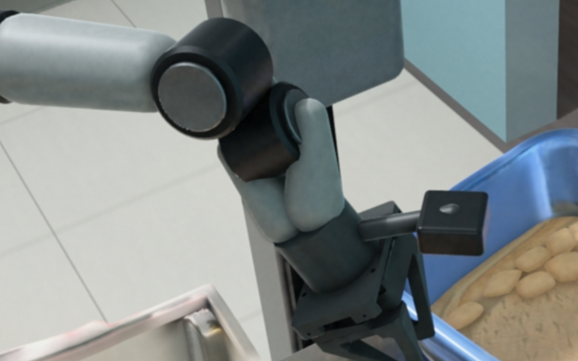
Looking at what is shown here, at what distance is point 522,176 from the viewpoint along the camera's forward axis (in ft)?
3.746

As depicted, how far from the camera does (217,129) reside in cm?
77.2

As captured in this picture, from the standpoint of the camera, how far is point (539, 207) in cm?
116.5

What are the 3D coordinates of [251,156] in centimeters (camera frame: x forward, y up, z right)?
(80.2, 1.5, -2.4)

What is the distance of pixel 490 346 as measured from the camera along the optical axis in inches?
42.25

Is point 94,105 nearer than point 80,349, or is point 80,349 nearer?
point 94,105

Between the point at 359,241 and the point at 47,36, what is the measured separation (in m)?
0.243

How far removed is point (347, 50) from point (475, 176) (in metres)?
0.211

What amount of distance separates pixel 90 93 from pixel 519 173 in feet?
1.591

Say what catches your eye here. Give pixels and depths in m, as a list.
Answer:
- beige dough chunk (475, 309): 1.092 m

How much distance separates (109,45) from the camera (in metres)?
0.788

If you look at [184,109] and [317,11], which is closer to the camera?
[184,109]

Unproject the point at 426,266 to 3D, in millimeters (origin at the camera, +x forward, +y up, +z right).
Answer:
(1093, -76, 121)

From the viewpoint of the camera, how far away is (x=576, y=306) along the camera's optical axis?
1.086m

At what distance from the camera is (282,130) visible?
0.788 m

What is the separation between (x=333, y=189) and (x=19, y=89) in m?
0.217

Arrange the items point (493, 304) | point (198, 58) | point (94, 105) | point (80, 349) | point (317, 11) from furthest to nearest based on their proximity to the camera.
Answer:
point (317, 11)
point (493, 304)
point (80, 349)
point (94, 105)
point (198, 58)

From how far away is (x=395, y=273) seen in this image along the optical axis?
0.828m
